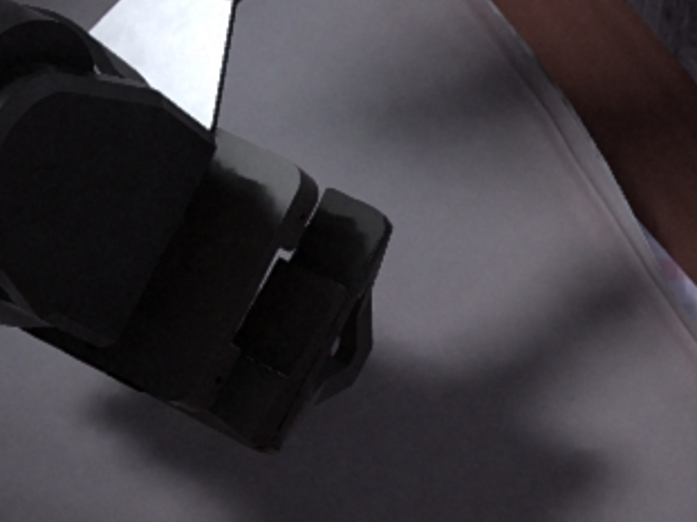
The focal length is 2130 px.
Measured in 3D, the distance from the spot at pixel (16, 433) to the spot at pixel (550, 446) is 0.159 meters.
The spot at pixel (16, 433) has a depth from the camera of 0.634 meters.
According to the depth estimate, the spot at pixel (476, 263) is 0.696 meters from the camera.
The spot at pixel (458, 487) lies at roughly 0.622 meters from the camera.
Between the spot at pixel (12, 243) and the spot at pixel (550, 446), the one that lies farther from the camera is the spot at pixel (550, 446).
